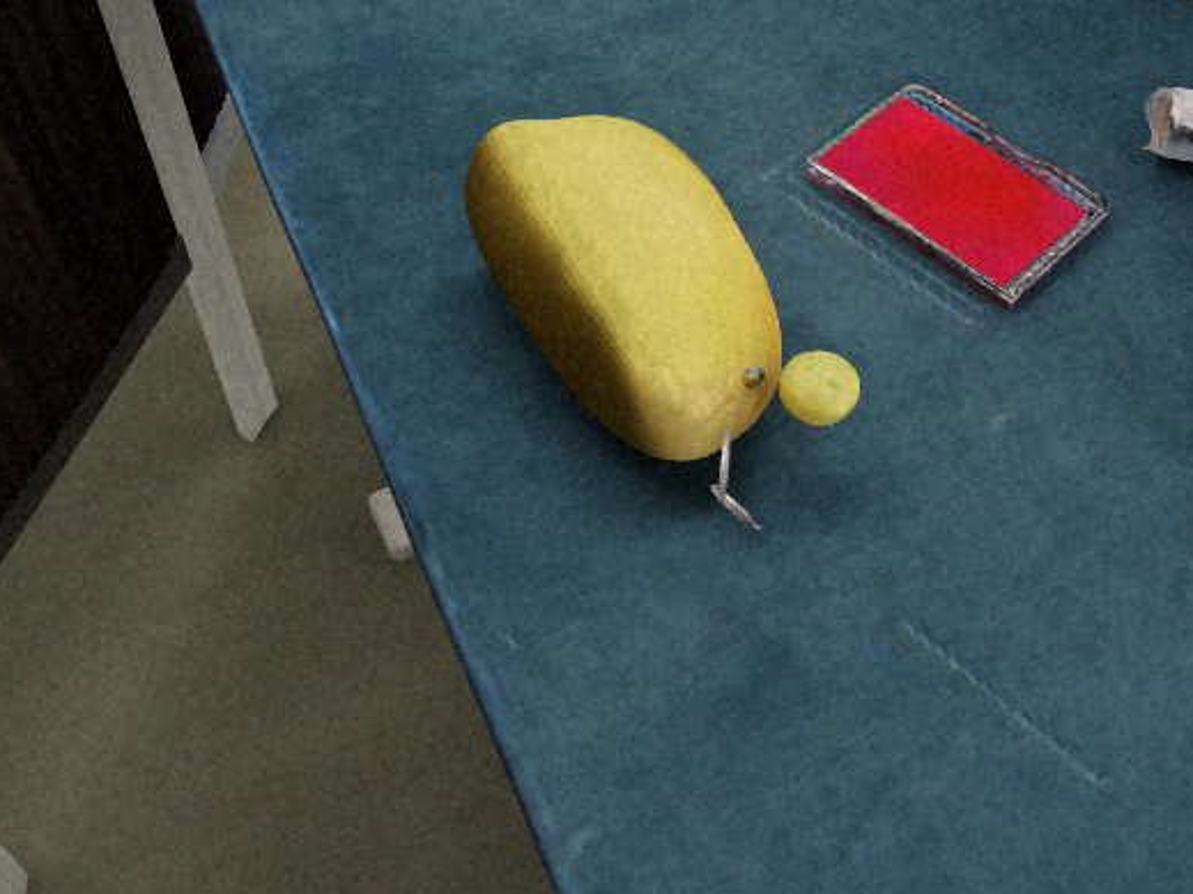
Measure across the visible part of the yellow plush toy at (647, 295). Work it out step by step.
Real size ≈ 16.0 cm
Opposite edges: (514, 122), (749, 427)
Apparent size = √((749 − 514)² + (427 − 122)²) = 385 px
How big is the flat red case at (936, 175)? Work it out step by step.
Real size ≈ 12.8 cm
Opposite edges: (857, 122), (1064, 260)
Apparent size = √((1064 − 857)² + (260 − 122)²) = 249 px
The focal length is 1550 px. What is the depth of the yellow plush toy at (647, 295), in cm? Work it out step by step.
Depth = focal length × real size ÷ apparent size = 1550 × 16.0 ÷ 385 = 64.4 cm
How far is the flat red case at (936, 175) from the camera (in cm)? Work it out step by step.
Depth = focal length × real size ÷ apparent size = 1550 × 12.8 ÷ 249 = 79.7 cm
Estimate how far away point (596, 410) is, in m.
0.62
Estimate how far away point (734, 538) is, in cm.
64.0
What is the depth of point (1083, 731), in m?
0.59
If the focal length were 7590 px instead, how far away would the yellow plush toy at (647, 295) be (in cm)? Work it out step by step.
Depth = focal length × real size ÷ apparent size = 7590 × 16.0 ÷ 385 = 315.4 cm
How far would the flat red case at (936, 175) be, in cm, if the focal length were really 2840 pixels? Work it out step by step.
Depth = focal length × real size ÷ apparent size = 2840 × 12.8 ÷ 249 = 146.0 cm
